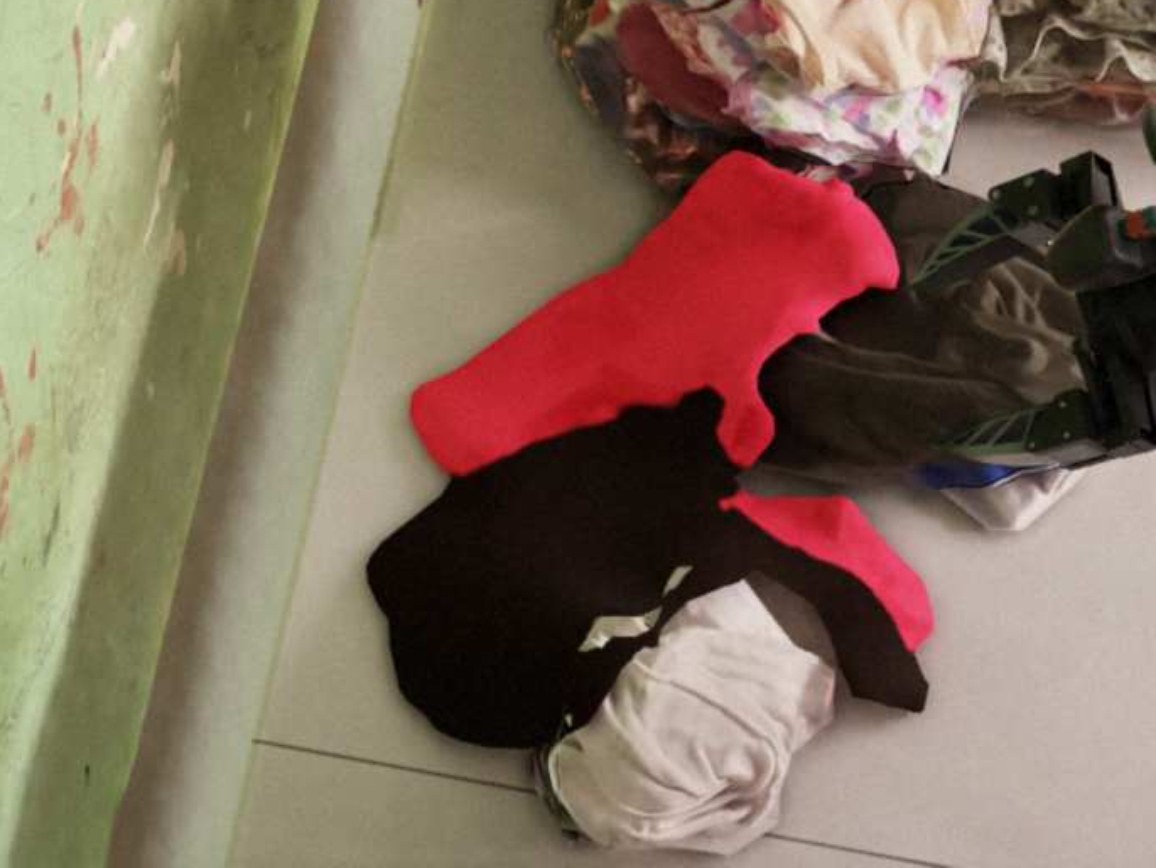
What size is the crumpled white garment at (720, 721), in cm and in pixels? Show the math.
Real size ≈ 15.0 cm
Opposite edges: (583, 833), (807, 652)
Size in pixels = sqrt((807 - 583)^2 + (833 - 652)^2) = 288 px
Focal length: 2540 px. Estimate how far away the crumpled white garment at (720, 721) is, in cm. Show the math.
Depth = focal length * real size / size in pixels = 2540 * 15.0 / 288 = 132.3 cm
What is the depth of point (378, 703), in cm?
138.6
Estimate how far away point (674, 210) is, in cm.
148.2
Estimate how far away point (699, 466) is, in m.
1.40
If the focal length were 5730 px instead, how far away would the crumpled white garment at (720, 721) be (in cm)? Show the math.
Depth = focal length * real size / size in pixels = 5730 * 15.0 / 288 = 298.4 cm
